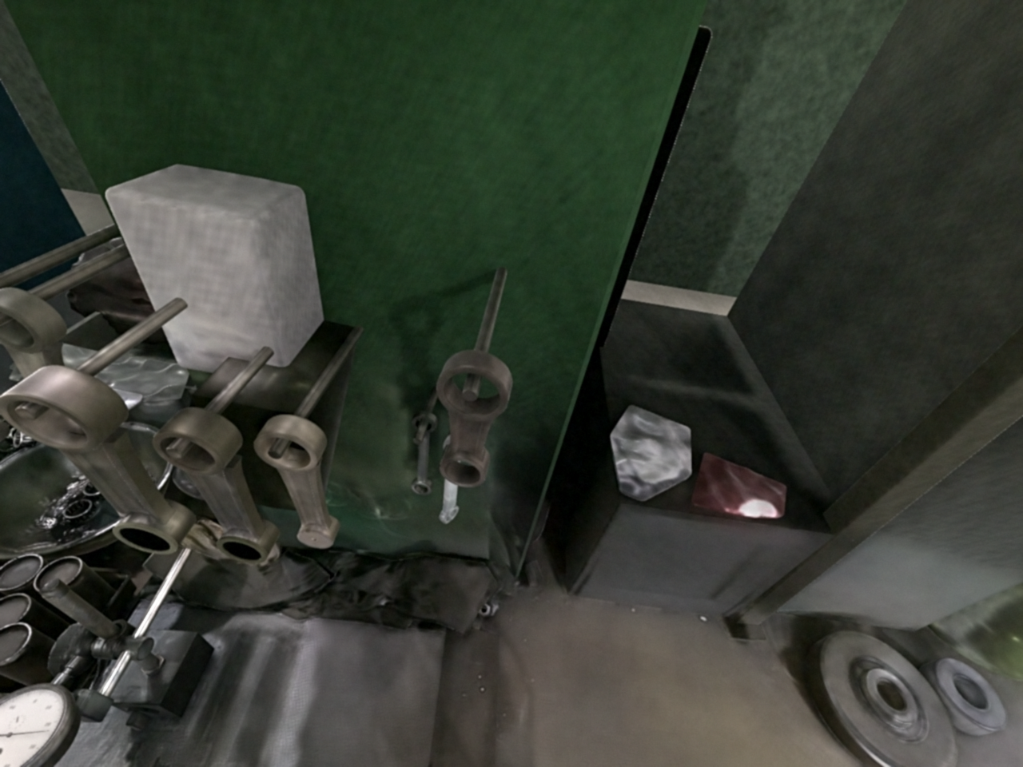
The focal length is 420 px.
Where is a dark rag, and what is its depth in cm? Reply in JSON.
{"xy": [364, 589], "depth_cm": 54.5}
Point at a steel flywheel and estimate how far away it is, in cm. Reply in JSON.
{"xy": [857, 699], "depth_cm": 53.0}
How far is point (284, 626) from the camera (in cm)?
52.0
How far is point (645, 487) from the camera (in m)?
0.446
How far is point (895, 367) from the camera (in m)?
0.444
